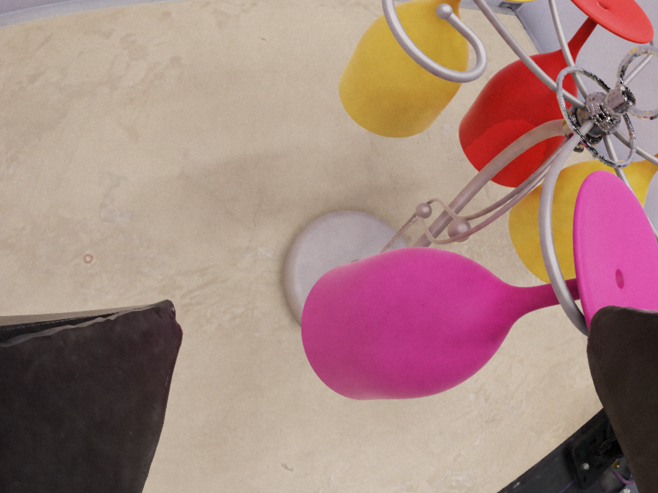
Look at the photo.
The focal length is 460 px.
Q1. Which lies at a shorter distance from the camera: the silver wine glass rack at 314,254 or point 145,450?
A1. Point 145,450 sits closer.

Q2. Which lies at a shorter distance from the camera: point 132,453 or the pink wine glass at 356,314?
A2. Point 132,453 sits closer.

Q3. Which lies at a shorter distance from the camera: point 606,434 or point 112,128?
A3. Point 112,128 sits closer.

Q4. Which lies at a shorter distance from the camera: point 435,0 or point 288,4?
A4. Point 435,0 sits closer.

Q5. Estimate depth: point 423,407.
A5. I'd estimate 457 mm.

Q6. If I drew a straight line from the pink wine glass at 356,314 to the silver wine glass rack at 314,254, how long would it be?
A6. The distance is about 241 mm.

